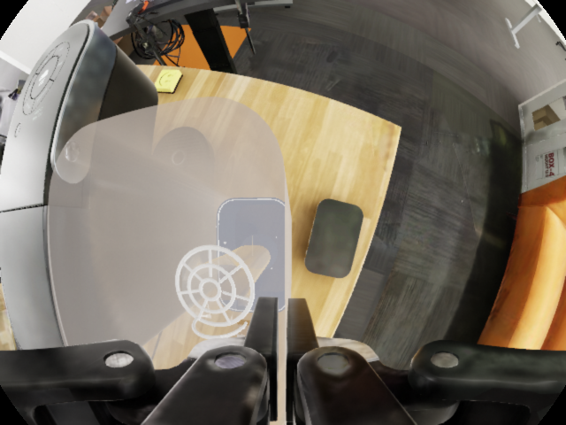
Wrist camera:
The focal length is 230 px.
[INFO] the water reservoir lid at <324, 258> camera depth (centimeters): 34.6
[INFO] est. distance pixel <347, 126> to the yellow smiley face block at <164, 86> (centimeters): 38.1
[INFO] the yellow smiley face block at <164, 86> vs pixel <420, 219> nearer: yellow smiley face block at <164, 86>
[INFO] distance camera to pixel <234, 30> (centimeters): 119.3
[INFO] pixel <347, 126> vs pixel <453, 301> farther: pixel <453, 301>
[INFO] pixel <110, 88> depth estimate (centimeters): 12.1
